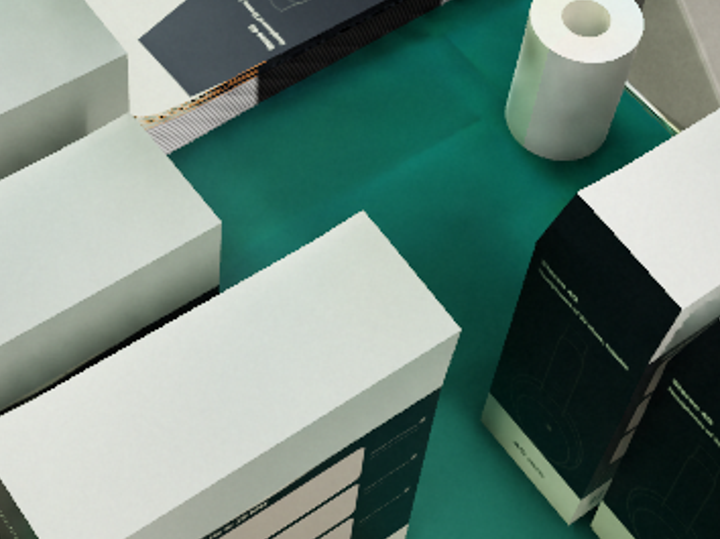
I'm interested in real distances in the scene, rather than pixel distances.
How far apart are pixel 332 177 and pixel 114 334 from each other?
0.393 meters

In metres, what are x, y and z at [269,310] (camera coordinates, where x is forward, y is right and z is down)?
(0.751, -0.045, 0.020)

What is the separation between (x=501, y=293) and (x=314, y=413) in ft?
1.361

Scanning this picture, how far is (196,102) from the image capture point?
1.138 meters

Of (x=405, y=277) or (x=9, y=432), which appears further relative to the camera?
(x=405, y=277)

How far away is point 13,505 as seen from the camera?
70.7 centimetres

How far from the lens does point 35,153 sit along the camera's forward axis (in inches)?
33.78

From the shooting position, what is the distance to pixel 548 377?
0.937 m

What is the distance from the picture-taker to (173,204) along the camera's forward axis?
77.9 cm

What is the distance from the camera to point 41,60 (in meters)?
0.828

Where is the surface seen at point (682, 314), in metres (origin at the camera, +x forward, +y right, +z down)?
(0.776, 0.165, 0.023)

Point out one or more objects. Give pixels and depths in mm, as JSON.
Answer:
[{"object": "white roll", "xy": [560, 106], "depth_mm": 1129}]

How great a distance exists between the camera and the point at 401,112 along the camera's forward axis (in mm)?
1201

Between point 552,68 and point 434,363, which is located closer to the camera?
point 434,363

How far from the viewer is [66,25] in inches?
33.10

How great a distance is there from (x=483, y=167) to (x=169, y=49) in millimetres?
256

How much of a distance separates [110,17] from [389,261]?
492 millimetres

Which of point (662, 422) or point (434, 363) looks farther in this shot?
point (662, 422)
